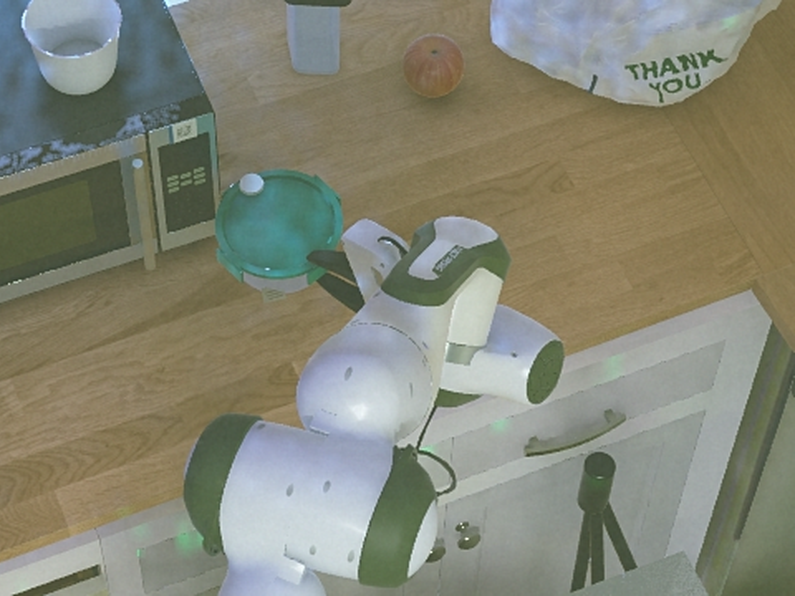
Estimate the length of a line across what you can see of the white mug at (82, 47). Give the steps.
True span ~ 9.3 cm
Opposite edges: (31, 47), (117, 47)
Apparent span = 117 - 31 = 86 px
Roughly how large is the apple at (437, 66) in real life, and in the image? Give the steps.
True span ~ 7.6 cm
Opposite edges: (402, 66), (465, 66)
Apparent span = 465 - 402 = 63 px
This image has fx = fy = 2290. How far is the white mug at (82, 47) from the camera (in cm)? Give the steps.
Depth = focal length * true span / apparent span = 2290 * 9.3 / 86 = 247.6 cm
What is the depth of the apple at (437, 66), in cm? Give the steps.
Depth = focal length * true span / apparent span = 2290 * 7.6 / 63 = 276.3 cm
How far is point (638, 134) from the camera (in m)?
2.78
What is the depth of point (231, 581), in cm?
190.7
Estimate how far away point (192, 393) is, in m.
2.60
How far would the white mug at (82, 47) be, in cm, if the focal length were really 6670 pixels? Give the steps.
Depth = focal length * true span / apparent span = 6670 * 9.3 / 86 = 721.3 cm
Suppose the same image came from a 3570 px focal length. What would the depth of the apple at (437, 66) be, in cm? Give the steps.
Depth = focal length * true span / apparent span = 3570 * 7.6 / 63 = 430.7 cm
